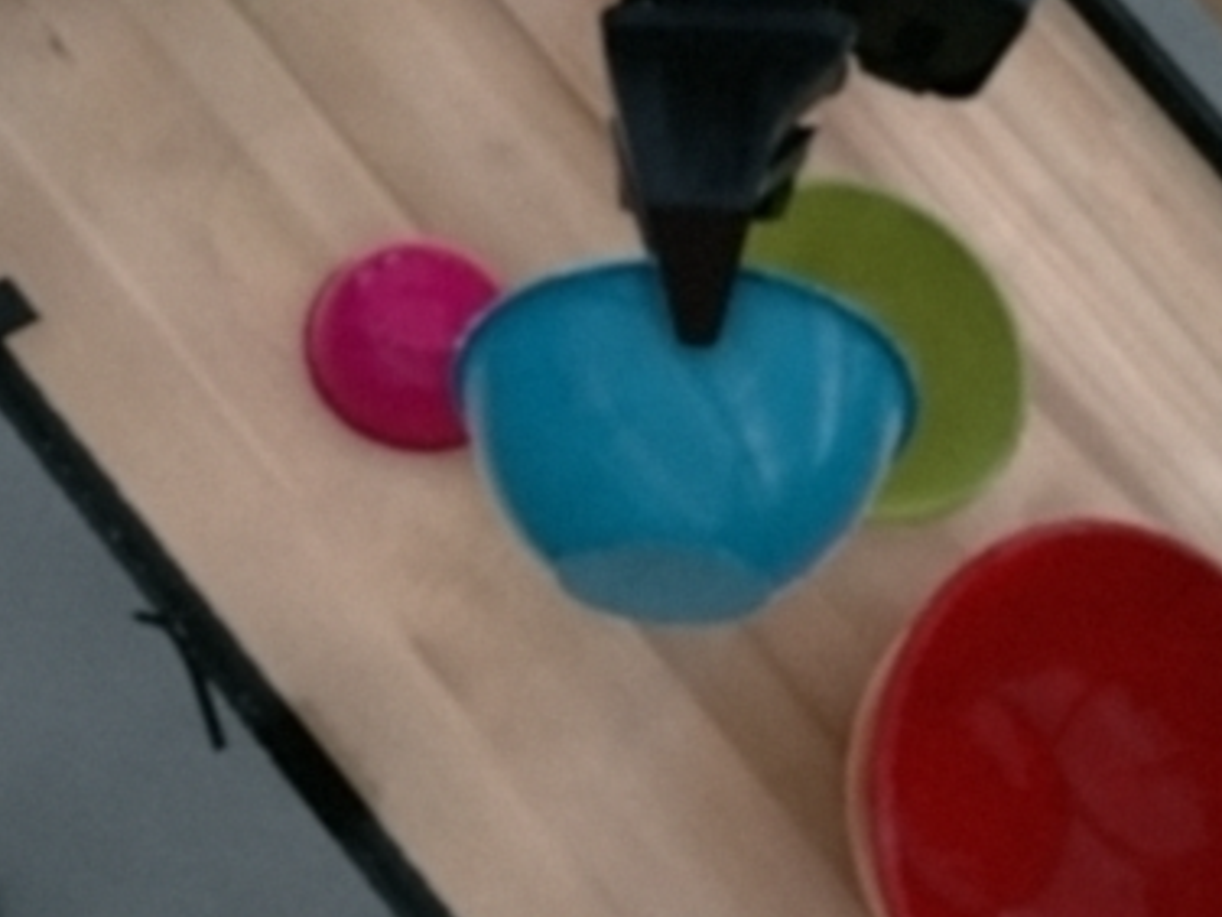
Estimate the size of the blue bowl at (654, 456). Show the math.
Actual size ≈ 11.9 cm
Edges: (542, 279), (825, 562)
Apparent size = √((825 - 542)² + (562 - 279)²) = 400 px
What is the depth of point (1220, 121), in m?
0.623
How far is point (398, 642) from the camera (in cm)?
40.3
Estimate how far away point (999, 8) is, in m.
0.213
